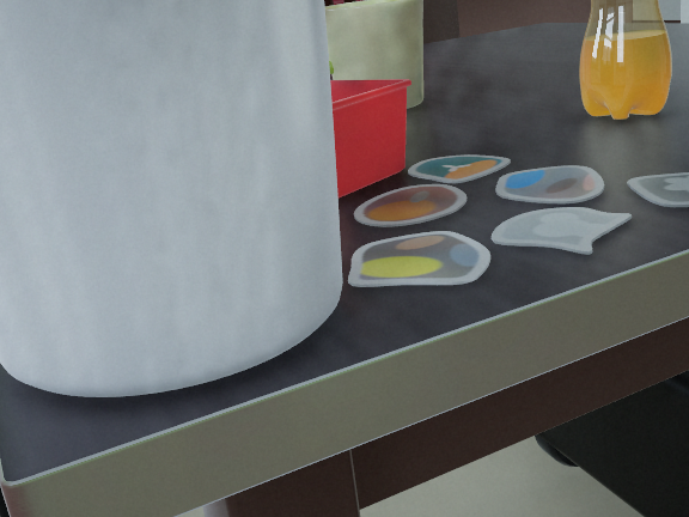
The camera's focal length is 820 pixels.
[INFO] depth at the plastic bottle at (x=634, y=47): 56.8 centimeters.
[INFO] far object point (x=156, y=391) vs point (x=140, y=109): Point (x=156, y=391).
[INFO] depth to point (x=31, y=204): 24.6 centimeters.
